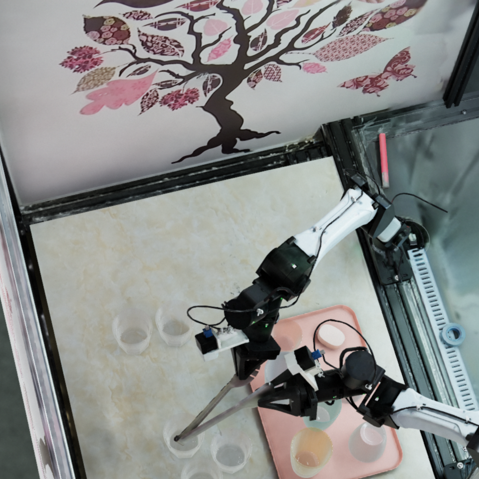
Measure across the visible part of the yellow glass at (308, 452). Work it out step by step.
Physical size ≈ 8.3 cm
Opposite edges: (290, 452), (332, 452)
Size in pixels = 332 - 290 = 42 px
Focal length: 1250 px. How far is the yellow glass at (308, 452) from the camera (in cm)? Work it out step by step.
Depth = focal length · physical size / size in pixels = 1250 · 8.3 / 42 = 247.0 cm
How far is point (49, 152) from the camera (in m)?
2.65
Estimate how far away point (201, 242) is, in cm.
276.4
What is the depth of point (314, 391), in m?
2.29
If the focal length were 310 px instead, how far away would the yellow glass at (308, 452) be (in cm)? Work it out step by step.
Depth = focal length · physical size / size in pixels = 310 · 8.3 / 42 = 61.3 cm
